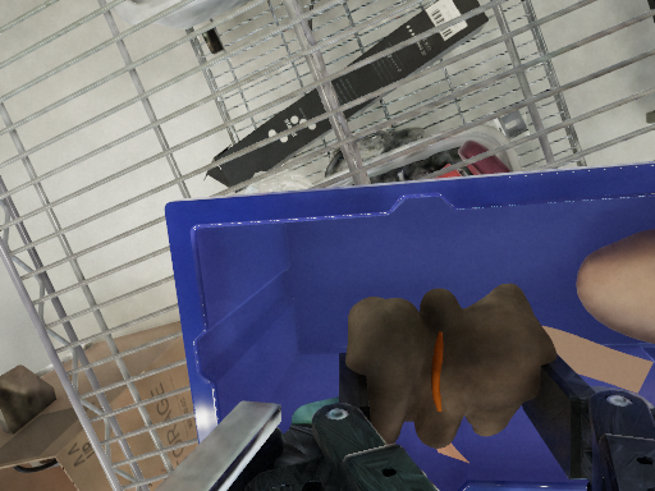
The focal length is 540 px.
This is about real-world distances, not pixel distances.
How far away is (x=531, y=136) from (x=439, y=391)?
0.220 meters

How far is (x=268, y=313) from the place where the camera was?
318mm

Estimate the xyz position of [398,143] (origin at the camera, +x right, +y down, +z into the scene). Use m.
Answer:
(0.116, -0.166, 0.882)

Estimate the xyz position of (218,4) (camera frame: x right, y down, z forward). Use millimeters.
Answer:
(-171, -377, 846)

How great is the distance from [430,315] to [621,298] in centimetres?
16.7

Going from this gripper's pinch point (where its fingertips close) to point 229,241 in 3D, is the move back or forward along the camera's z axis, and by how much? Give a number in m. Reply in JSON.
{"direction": "forward", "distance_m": 0.090}

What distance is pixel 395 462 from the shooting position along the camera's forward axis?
9.5 centimetres

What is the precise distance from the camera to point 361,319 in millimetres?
154

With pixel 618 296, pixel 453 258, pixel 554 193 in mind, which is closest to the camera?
pixel 554 193

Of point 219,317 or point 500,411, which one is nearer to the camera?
point 500,411

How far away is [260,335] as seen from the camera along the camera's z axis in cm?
29.3

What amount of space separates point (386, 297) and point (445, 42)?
537 mm

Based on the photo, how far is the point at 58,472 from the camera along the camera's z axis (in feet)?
3.506

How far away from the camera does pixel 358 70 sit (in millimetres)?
784

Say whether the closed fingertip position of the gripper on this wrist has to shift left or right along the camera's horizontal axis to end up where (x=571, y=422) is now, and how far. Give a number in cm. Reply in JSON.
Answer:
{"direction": "right", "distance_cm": 2.2}

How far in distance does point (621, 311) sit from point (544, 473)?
100 millimetres

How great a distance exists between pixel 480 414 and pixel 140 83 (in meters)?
0.308

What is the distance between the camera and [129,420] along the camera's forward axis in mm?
860

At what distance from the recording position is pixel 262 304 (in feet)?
1.031

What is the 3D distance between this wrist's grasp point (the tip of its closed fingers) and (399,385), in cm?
2.8

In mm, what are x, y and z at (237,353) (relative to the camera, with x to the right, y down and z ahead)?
(-44, 53, 265)

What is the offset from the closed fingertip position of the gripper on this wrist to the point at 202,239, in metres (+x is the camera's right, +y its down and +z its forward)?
(-0.089, -0.043, 0.063)

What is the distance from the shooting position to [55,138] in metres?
0.375

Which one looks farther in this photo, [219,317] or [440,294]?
[219,317]

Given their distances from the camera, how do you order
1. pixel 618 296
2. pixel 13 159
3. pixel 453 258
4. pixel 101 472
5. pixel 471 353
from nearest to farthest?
pixel 471 353
pixel 618 296
pixel 453 258
pixel 13 159
pixel 101 472

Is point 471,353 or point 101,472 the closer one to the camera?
point 471,353

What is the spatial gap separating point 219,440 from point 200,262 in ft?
0.439
